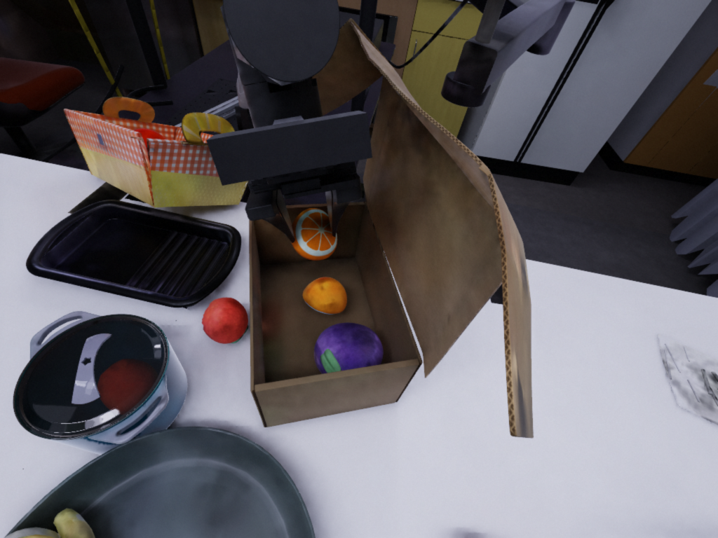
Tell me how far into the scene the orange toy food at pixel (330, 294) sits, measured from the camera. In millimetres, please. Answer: 411 millimetres.
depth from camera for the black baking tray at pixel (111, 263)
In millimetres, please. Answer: 452 millimetres.
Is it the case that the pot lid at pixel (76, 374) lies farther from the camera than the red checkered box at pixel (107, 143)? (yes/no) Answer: No.
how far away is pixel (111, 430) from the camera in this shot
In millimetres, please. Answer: 258 millimetres.
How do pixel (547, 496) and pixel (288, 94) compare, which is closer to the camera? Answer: Pixel (288, 94).
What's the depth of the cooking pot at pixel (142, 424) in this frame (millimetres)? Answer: 260 millimetres.
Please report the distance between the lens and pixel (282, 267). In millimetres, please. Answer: 484 millimetres.
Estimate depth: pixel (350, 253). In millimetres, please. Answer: 506 millimetres.
